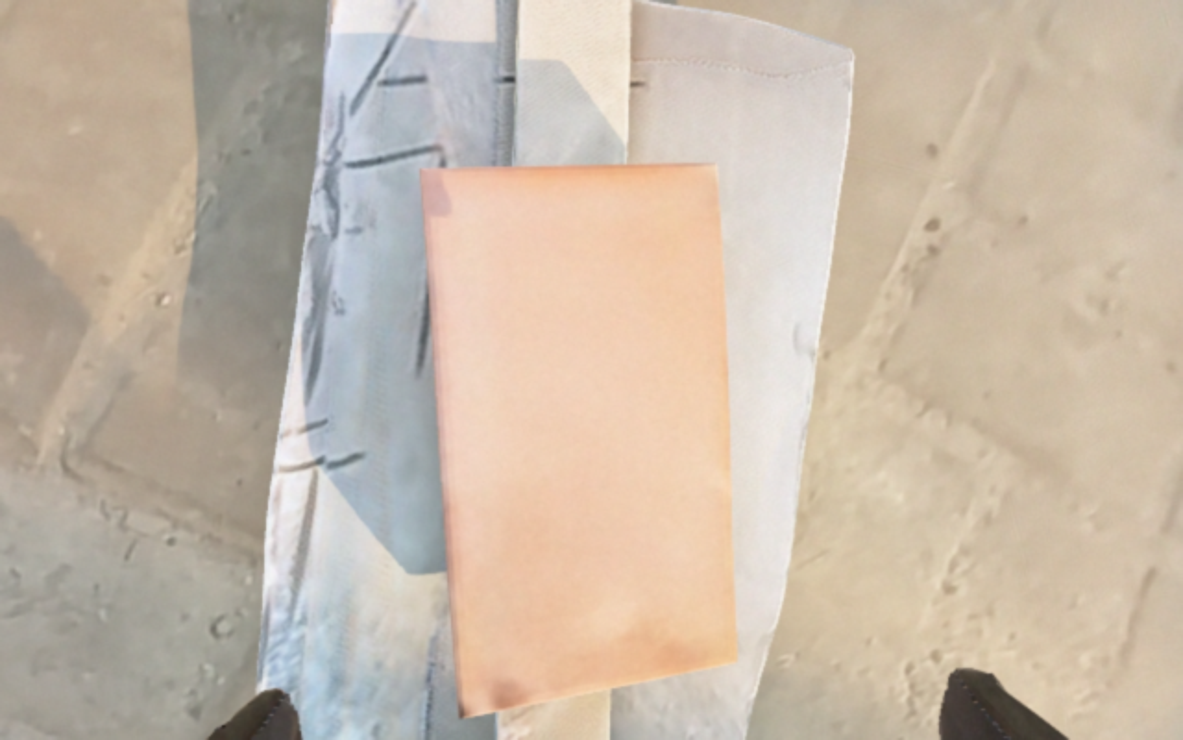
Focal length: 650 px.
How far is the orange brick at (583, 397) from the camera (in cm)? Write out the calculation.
Physical span: about 14.5 cm
Endpoints: (568, 164), (604, 689)
Span in pixels = sqrt((604 - 568)^2 + (689 - 164)^2) = 526 px
Depth = focal length * physical span / span in pixels = 650 * 14.5 / 526 = 17.9 cm
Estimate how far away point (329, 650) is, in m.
0.228
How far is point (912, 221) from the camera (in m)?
0.355
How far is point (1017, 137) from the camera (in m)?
0.367
